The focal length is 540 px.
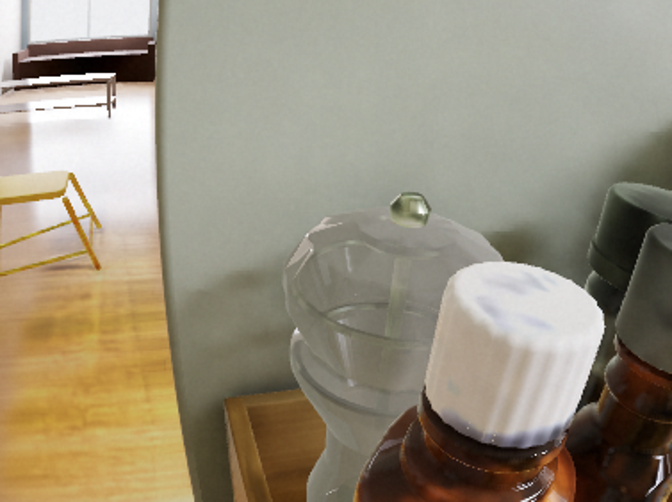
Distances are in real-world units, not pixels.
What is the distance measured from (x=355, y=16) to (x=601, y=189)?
0.130m

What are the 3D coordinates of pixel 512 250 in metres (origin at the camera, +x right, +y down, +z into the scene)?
(0.071, -0.001, 0.210)

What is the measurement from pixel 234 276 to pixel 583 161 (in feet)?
0.470

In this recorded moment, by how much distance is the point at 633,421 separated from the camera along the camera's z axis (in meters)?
0.097

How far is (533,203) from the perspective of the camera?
203 mm

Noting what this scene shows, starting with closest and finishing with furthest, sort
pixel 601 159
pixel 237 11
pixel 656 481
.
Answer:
pixel 656 481, pixel 237 11, pixel 601 159

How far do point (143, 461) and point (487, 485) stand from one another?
1448 mm

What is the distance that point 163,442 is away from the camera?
139.0 centimetres

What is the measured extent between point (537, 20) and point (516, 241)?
88 millimetres

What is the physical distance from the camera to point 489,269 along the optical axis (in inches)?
3.38

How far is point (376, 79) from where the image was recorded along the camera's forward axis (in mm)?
164

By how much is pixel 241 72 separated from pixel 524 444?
12.5 cm

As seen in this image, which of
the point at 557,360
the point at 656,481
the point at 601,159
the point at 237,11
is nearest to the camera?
the point at 557,360

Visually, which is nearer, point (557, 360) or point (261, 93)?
point (557, 360)

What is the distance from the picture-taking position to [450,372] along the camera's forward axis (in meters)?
0.078

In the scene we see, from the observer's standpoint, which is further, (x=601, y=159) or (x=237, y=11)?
(x=601, y=159)

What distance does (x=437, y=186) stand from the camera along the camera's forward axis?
0.614 feet

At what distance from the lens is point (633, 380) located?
96 millimetres

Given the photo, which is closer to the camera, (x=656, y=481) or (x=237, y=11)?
(x=656, y=481)

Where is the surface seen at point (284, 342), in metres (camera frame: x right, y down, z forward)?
(-0.019, 0.034, 0.198)

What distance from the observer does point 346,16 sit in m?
0.152

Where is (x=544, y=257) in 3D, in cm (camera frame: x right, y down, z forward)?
(8.8, 0.2, 21.8)

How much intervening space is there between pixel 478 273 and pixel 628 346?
39 millimetres
